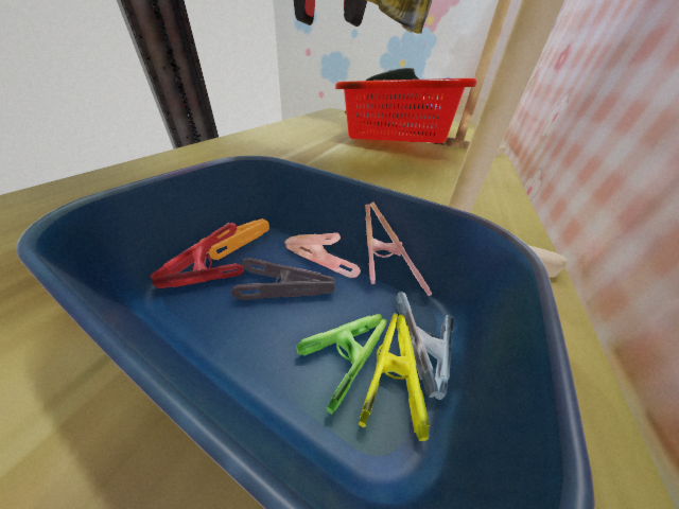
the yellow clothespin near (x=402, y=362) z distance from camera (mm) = 124
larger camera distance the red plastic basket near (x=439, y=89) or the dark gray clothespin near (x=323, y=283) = red plastic basket
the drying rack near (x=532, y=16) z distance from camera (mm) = 132
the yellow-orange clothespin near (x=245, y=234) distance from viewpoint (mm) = 206
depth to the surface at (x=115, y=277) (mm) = 145
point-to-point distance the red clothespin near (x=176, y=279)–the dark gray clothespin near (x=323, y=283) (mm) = 103
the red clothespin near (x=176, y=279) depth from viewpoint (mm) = 160
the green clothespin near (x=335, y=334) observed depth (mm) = 135
